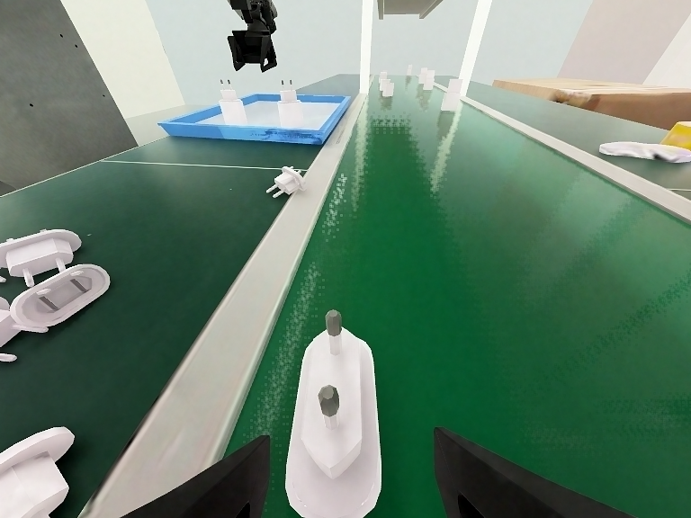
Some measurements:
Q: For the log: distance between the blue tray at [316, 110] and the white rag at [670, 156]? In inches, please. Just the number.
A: 29.6
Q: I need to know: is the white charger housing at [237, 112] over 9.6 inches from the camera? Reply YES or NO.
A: YES
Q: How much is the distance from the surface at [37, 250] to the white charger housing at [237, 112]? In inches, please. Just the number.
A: 18.1
